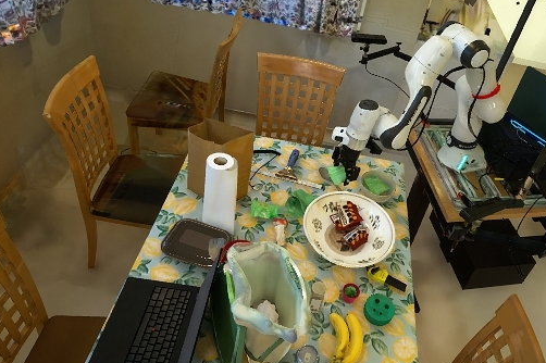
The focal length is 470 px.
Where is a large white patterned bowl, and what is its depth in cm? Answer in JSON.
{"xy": [384, 243], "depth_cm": 165.3}
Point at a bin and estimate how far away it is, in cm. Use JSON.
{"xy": [230, 327], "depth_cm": 118.7}
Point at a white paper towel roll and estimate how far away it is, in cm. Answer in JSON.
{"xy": [216, 187], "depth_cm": 148.8}
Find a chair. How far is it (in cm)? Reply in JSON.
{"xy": [128, 200], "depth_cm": 197.7}
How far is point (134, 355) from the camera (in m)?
1.224
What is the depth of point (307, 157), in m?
1.994
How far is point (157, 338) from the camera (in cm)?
127.1
